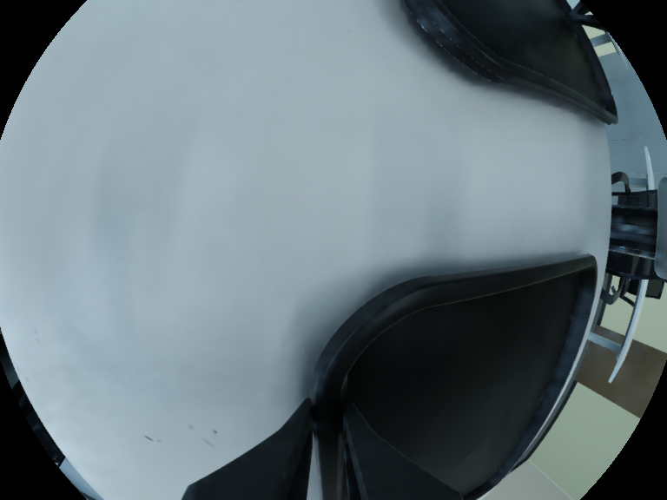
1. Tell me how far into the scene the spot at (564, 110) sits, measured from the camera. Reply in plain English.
From where the picture was taken, the spot at (564, 110) is about 5.2 in away.
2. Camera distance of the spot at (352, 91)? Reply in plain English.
The estimated depth of the spot at (352, 91) from the camera is 3.7 in.
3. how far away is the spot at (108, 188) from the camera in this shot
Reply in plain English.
The spot at (108, 188) is at a depth of 3.0 in.
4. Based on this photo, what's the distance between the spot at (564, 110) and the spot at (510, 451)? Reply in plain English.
Going straight from the spot at (564, 110) to the spot at (510, 451) covers 17.7 in.
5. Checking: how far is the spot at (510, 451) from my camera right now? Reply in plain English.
Measured from the camera, the spot at (510, 451) is 7.9 in away.
